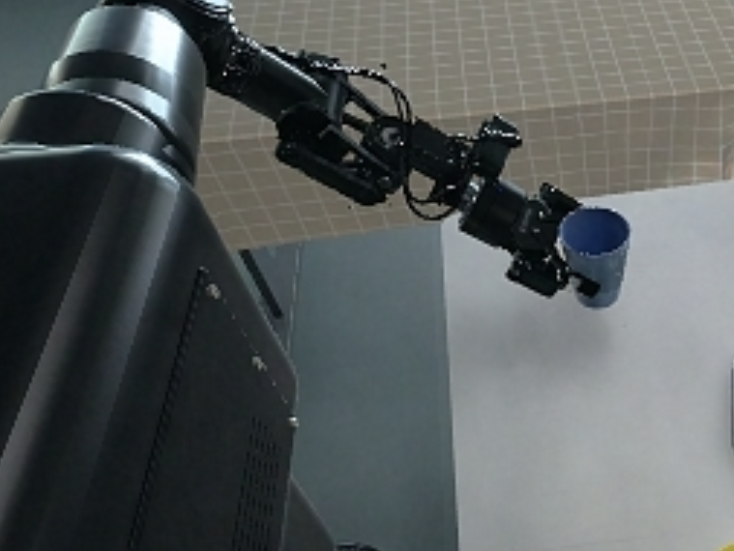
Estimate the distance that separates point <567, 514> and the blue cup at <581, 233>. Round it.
approx. 13 inches

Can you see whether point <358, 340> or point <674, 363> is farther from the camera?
point <358, 340>

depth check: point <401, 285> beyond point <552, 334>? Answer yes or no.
yes

